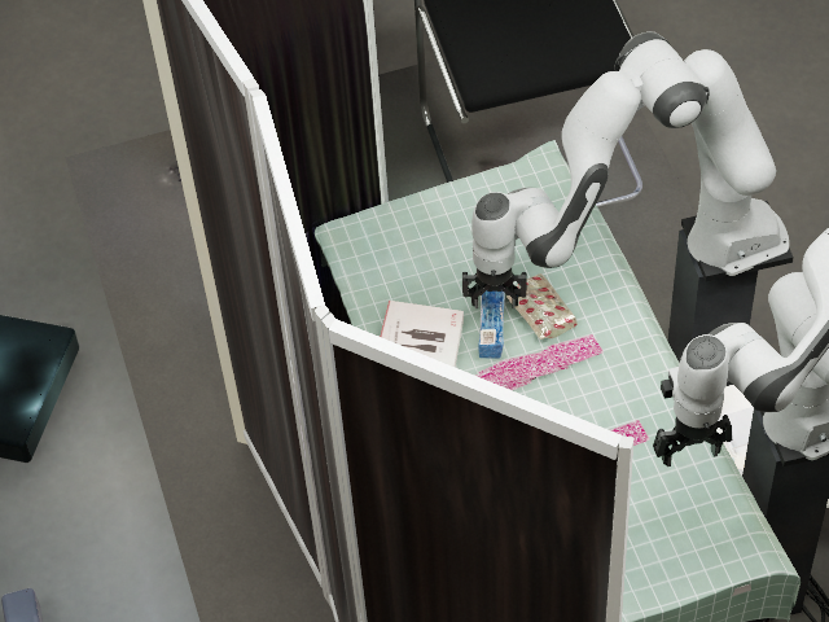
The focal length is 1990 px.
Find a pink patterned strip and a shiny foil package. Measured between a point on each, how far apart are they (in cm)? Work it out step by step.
Pink patterned strip: pixel (516, 366), depth: about 427.4 cm
Shiny foil package: pixel (555, 312), depth: about 431.4 cm
Offset across the image: about 14.3 cm
Depth offset = 431.4 - 427.4 = 4.0 cm
Distance = sqrt(offset across the image^2 + depth offset^2) = sqrt(14.3^2 + 4.0^2) = 14.8 cm
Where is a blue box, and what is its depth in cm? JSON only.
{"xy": [491, 325], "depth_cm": 429.1}
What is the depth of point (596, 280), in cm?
441.7
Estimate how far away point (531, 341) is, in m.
4.325
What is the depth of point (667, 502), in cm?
406.7
